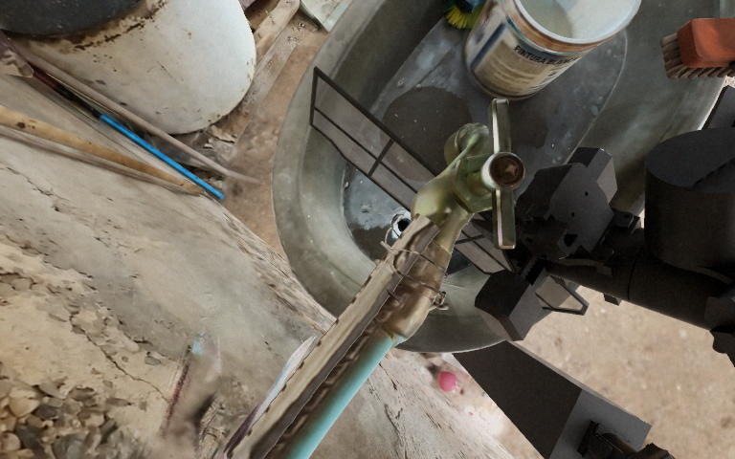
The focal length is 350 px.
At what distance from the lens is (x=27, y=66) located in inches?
19.10

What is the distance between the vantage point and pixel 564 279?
30.1cm

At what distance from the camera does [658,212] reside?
201mm

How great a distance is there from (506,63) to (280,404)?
0.562m

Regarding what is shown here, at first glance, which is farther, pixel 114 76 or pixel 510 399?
pixel 114 76

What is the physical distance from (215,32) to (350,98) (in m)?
0.873

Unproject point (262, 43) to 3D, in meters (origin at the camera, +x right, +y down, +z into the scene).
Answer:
(-0.398, -0.707, 1.335)

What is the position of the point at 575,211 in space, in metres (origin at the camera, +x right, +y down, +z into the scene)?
(0.149, -0.013, 0.251)

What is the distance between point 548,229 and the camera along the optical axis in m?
0.241

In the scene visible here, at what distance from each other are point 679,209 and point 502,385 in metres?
0.771

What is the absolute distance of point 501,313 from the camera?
27.3 centimetres

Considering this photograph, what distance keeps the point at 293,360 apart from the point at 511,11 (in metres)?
0.494

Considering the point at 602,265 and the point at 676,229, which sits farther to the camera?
the point at 602,265

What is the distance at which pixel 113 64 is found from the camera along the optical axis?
849 mm

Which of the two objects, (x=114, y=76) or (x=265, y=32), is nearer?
(x=114, y=76)

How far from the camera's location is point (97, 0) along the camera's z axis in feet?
2.274

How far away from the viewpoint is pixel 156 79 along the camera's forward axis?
3.137ft
